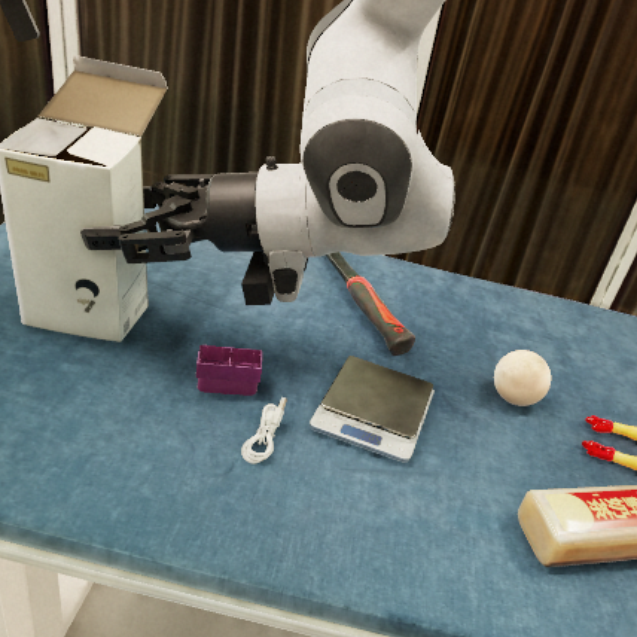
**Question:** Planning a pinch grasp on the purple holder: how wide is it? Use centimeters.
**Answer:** roughly 6.2 cm

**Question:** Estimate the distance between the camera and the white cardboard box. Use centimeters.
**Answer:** roughly 56.3 cm

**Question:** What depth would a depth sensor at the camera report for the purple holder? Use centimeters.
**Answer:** roughly 63.6 cm

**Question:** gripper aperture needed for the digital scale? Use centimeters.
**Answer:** roughly 10.2 cm

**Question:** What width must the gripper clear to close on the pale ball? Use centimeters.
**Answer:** roughly 6.1 cm

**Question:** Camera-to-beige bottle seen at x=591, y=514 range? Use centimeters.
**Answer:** roughly 55.5 cm

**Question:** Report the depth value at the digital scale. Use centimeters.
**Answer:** roughly 64.3 cm

